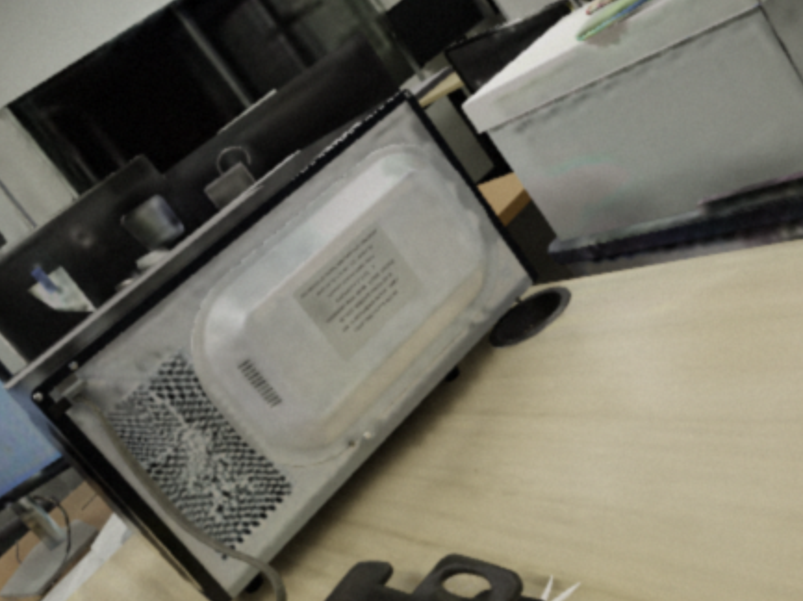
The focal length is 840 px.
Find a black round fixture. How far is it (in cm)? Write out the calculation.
Position in the image: (544, 299)
Endpoints: (489, 343), (569, 290)
Size in the image = sqrt((569 - 489)**2 + (343 - 290)**2) = 96 px
True size ~ 9.5 cm
Depth = focal length * true size / size in the image = 840 * 9.5 / 96 = 83.1 cm
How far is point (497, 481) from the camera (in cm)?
62.5
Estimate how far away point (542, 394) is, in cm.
69.4
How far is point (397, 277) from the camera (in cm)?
74.5
